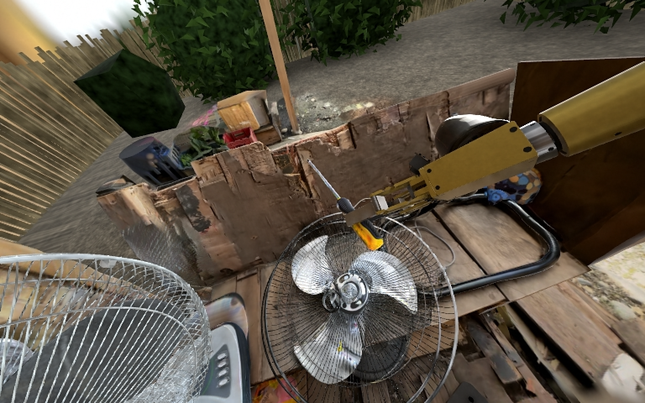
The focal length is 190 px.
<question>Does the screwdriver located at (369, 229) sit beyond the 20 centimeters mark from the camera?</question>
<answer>Yes</answer>
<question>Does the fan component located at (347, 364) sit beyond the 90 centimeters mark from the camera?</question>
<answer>No</answer>
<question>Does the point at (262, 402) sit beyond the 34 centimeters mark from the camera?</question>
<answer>Yes</answer>
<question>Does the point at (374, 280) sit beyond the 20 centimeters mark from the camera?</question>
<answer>Yes</answer>
